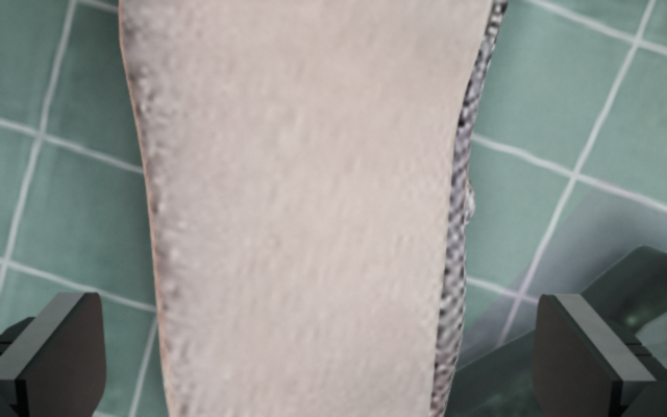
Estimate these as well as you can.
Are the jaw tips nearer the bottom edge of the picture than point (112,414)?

no

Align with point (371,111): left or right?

right

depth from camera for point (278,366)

170 millimeters

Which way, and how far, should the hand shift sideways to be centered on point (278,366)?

left 10 millimeters

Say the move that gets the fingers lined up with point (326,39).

right 2 millimeters, then up 56 millimeters

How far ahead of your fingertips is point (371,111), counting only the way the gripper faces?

25 millimeters

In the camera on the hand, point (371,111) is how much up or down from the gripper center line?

up 40 millimeters

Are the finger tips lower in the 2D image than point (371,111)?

yes

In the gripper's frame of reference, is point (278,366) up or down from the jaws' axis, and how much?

down 17 millimeters

